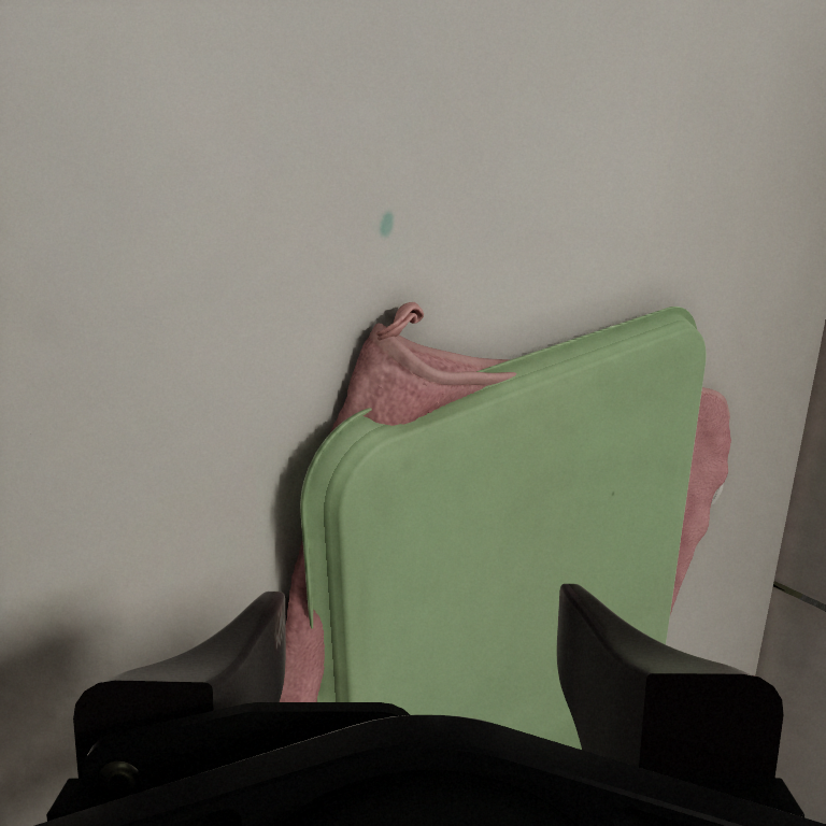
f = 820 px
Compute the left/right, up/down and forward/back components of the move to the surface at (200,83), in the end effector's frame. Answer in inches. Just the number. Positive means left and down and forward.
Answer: (2.6, -5.5, 2.9)
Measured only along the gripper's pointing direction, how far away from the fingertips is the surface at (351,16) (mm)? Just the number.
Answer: 107
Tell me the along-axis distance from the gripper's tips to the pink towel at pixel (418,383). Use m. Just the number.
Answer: 0.110
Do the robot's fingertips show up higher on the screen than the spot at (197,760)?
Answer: yes
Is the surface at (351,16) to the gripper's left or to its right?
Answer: left
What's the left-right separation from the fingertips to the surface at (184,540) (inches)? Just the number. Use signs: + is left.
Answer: 3.3
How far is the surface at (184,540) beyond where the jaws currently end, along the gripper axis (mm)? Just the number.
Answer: 82
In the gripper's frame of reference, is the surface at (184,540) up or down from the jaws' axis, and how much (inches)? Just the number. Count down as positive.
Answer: 0.4
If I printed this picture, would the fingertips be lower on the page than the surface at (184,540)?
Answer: yes
